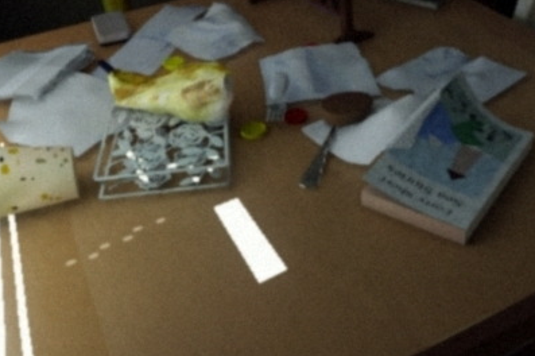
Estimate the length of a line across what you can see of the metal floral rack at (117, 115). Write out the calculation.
True span ≈ 15.9 cm
Edges: (99, 152), (230, 152)
Apparent span = 230 − 99 = 131 px
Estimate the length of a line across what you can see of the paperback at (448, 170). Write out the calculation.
True span ≈ 11.4 cm
Edges: (414, 140), (490, 206)
Apparent span = √((490 − 414)² + (206 − 140)²) = 101 px
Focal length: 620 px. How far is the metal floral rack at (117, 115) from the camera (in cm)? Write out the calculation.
Distance = focal length × true span / apparent span = 620 × 15.9 / 131 = 75.3 cm
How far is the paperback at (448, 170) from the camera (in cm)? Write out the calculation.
Distance = focal length × true span / apparent span = 620 × 11.4 / 101 = 70.0 cm
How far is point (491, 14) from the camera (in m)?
1.072
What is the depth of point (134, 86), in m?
0.824
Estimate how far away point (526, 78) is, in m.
0.891
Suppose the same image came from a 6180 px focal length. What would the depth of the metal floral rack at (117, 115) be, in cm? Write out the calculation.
Distance = focal length × true span / apparent span = 6180 × 15.9 / 131 = 750.1 cm
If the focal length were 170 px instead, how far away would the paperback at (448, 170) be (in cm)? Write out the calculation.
Distance = focal length × true span / apparent span = 170 × 11.4 / 101 = 19.2 cm
